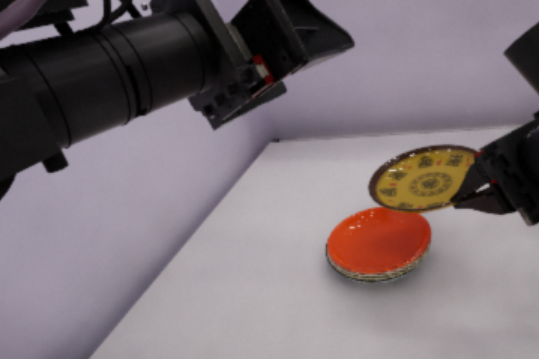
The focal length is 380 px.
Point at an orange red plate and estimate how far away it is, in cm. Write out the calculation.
Location: (370, 239)
Edges: (327, 240), (430, 240)
Size in pixels = 430 - 327 = 103 px
True size: about 15.1 cm
Depth = focal length * true size / size in pixels = 380 * 15.1 / 103 = 55.7 cm
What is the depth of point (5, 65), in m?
0.175
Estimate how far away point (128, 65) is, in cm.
20.9
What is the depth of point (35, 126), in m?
0.162
